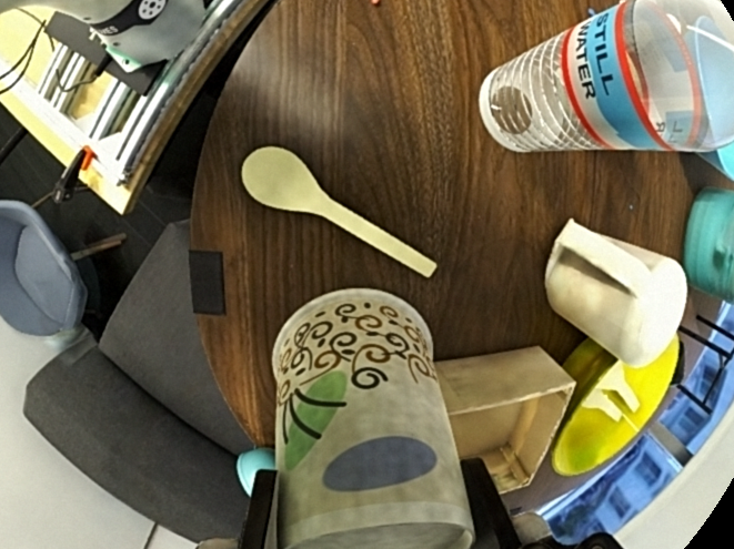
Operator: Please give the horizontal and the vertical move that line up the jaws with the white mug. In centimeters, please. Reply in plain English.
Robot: That's 16.9 cm to the right and 3.4 cm up.
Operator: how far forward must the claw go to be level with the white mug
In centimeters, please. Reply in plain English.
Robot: About 6.0 cm along the axis.
